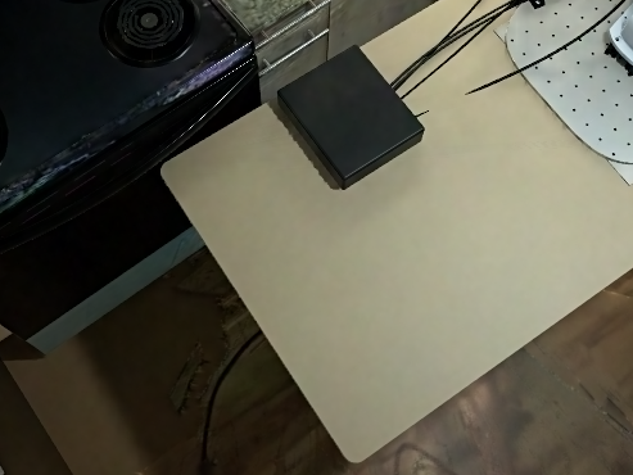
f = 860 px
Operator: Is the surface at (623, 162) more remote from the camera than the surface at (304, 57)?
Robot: No.
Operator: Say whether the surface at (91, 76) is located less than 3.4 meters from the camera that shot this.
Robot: Yes.
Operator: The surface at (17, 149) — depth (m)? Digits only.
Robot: 1.58
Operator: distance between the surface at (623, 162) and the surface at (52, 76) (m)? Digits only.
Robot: 1.14
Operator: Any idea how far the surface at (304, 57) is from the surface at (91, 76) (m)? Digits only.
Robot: 0.60
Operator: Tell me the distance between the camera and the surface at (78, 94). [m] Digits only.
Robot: 1.62
